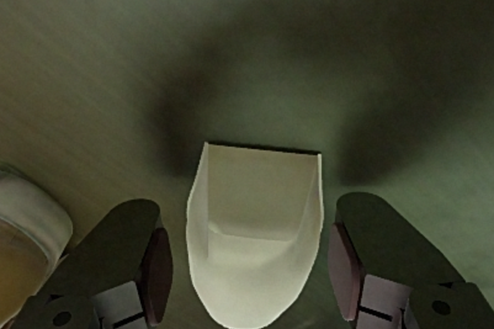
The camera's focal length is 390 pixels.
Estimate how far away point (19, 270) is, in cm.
20.2
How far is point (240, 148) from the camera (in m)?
0.188
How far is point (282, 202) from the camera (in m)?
0.170
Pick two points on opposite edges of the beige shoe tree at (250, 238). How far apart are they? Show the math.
Real size ≈ 6.9 cm
Endpoints: (186, 232), (319, 246)
Size in pixels = √((319 − 186)² + (246 − 232)²) = 134 px
